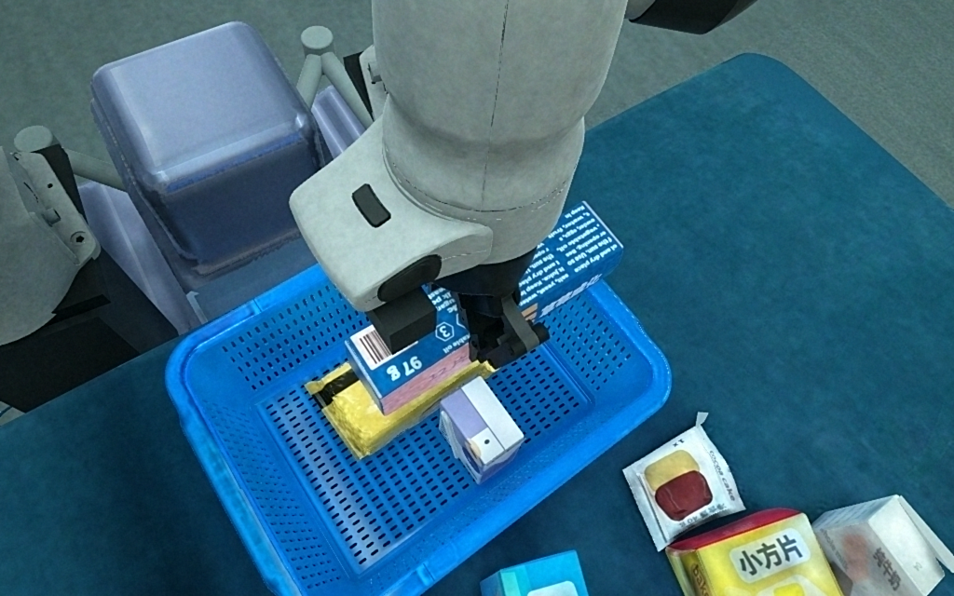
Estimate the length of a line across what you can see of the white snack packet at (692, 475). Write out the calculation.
Real size ≈ 9.3 cm
Edge pixels: (636, 500), (725, 461)
Size in pixels = sqrt((725 - 636)^2 + (500 - 461)^2) = 97 px
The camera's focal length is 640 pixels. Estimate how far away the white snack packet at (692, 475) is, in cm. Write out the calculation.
Distance from the camera = focal length * real size / size in pixels = 640 * 9.3 / 97 = 61.4 cm
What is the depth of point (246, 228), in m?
0.81
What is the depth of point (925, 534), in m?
0.49
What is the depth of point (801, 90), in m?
0.83
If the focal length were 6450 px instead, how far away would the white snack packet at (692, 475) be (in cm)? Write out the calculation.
Distance from the camera = focal length * real size / size in pixels = 6450 * 9.3 / 97 = 618.4 cm
